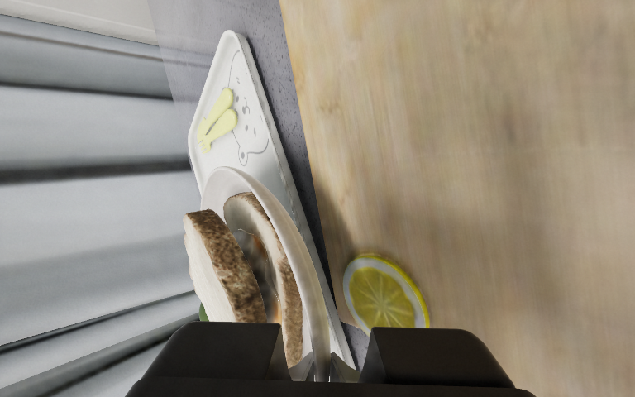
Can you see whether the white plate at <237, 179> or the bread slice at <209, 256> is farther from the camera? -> the white plate
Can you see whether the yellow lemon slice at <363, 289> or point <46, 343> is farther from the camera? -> point <46, 343>
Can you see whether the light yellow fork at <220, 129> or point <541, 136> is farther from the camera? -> the light yellow fork at <220, 129>
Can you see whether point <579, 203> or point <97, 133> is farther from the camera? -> point <97, 133>
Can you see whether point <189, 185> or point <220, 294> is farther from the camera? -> point <189, 185>
